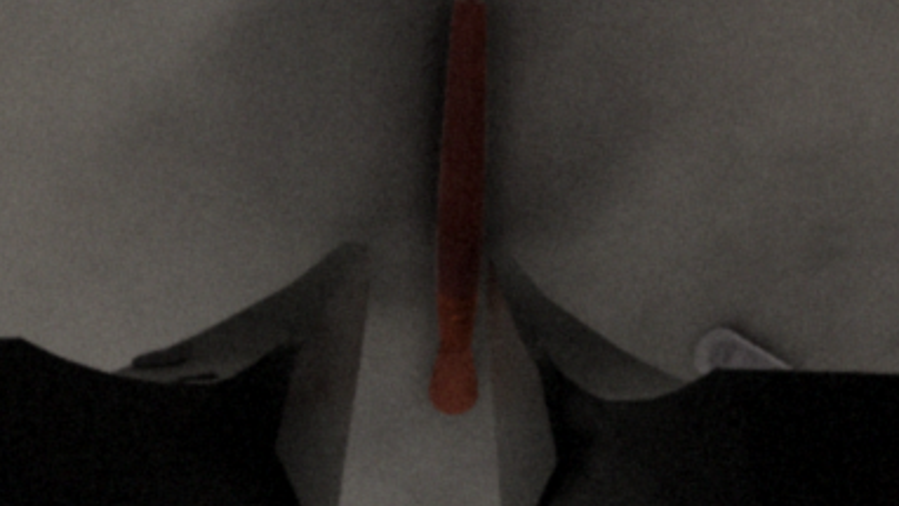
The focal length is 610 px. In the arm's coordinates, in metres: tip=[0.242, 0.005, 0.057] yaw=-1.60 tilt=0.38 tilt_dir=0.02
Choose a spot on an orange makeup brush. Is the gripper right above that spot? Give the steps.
Orange makeup brush: pixel (460, 97)
Spot straight below the gripper: (432, 206)
Error right in the picture ≈ 0.006 m
Error up in the picture ≈ 0.033 m
Picture right, in the arm's axes = (cos(yaw), sin(yaw)) = (cos(-1.60), sin(-1.60)) = (-0.029, -1.000)
Picture up, in the arm's axes = (-sin(yaw), cos(yaw)) = (1.000, -0.029)
Move = error right × picture right + error up × picture up = 0.006 × (-0.029, -1.000) + 0.033 × (1.000, -0.029) = (0.033, -0.007) m
Target = tip + move = (0.242, 0.005) + (0.033, -0.007) = (0.275, -0.002) m
Distance to move = √(0.033² + (-0.007)²) = 0.034 m
Lined up (within 0.02 m)? 0.034 ≥ 0.02, so no
